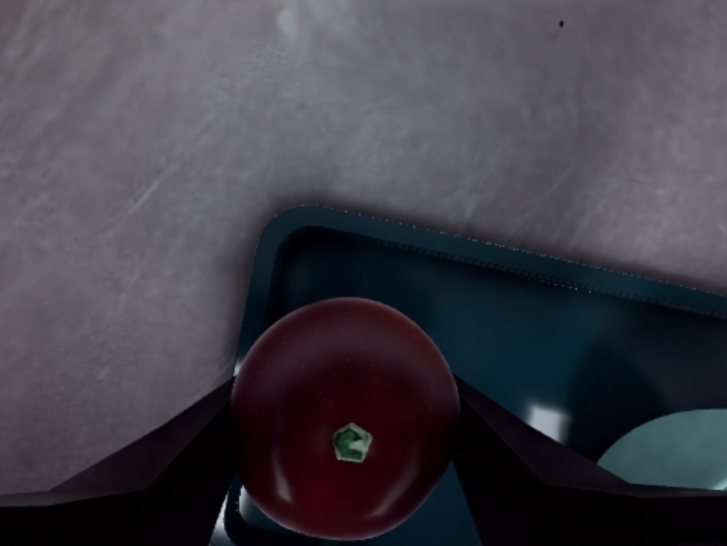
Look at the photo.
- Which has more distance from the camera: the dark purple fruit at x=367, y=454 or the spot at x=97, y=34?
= spot at x=97, y=34
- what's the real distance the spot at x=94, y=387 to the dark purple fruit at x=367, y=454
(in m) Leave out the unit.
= 0.139
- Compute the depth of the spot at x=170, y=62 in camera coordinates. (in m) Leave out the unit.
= 0.152
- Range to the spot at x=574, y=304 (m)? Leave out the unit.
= 0.171
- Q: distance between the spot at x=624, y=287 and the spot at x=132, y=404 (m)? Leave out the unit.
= 0.224
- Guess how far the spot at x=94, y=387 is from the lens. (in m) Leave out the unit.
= 0.161
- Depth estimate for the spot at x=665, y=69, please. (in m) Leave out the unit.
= 0.167
